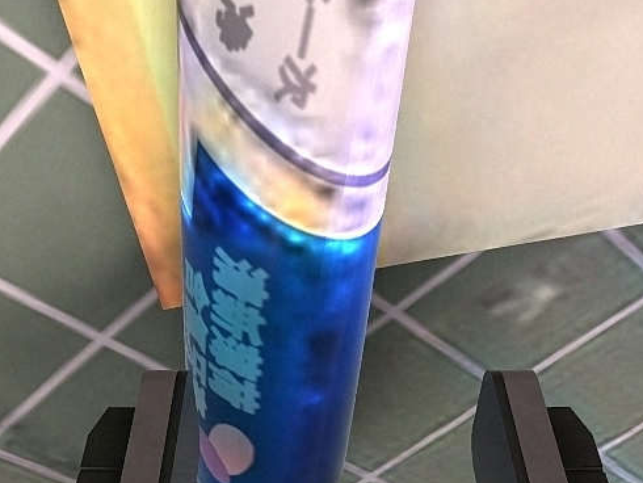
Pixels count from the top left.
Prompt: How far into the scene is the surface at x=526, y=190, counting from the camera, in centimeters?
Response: 17.8 cm

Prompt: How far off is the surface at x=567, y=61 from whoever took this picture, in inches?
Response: 6.2 in

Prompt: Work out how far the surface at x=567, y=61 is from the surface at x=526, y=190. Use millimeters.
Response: 30 mm

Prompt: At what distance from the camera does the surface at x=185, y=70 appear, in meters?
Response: 0.132 m

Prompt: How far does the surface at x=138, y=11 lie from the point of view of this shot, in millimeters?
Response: 140 mm

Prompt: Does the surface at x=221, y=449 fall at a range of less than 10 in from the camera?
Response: Yes

